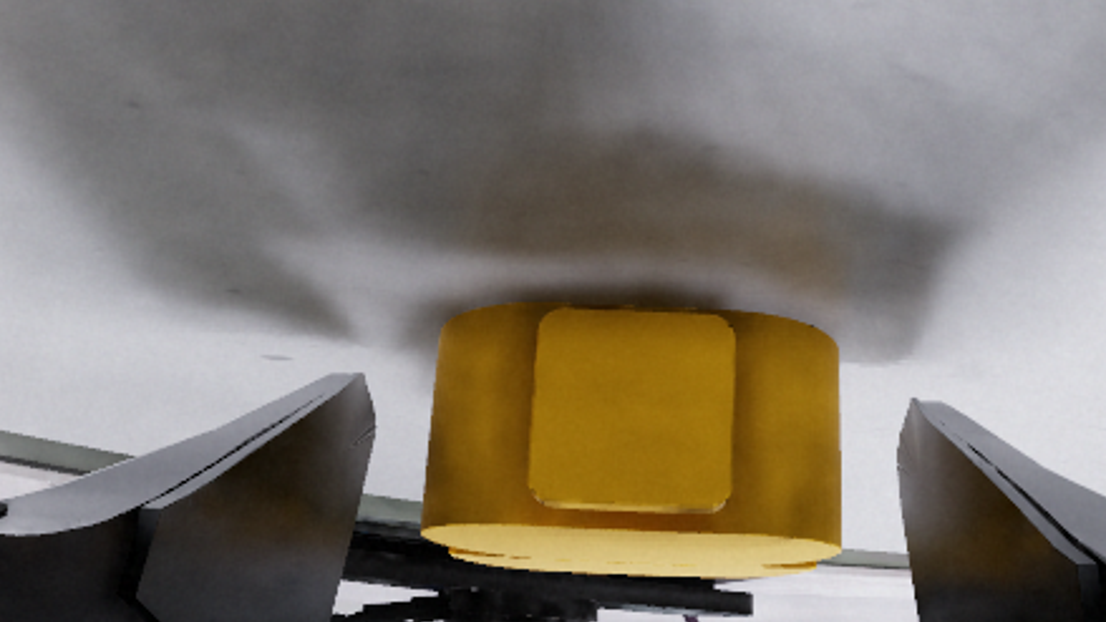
**The oval yellow toy brick at (752, 472): how wide in cm?**
5.9 cm.

